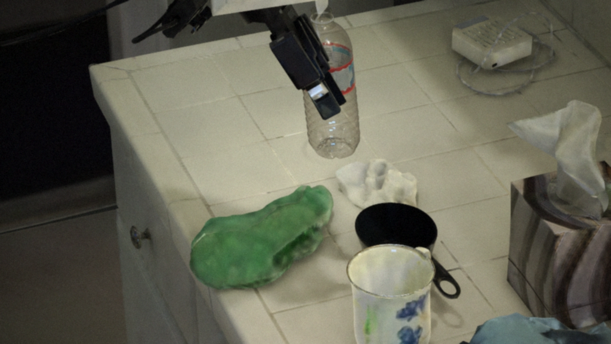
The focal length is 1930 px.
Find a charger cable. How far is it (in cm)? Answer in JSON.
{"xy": [463, 82], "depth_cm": 245.3}
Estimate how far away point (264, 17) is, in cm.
198.1
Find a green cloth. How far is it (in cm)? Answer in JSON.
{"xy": [252, 260], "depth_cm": 209.4}
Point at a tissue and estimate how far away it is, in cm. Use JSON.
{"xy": [570, 183], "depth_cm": 198.2}
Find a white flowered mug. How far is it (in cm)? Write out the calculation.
Position in the image: (380, 301)
Edges: (352, 294), (430, 294)
Span in pixels = 430 − 352 = 78 px
Actual span ≈ 7.8 cm
Distance from the camera = focal length × actual span / span in pixels = 1930 × 7.8 / 78 = 193.0 cm
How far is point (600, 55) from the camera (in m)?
2.50
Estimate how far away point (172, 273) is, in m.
2.34
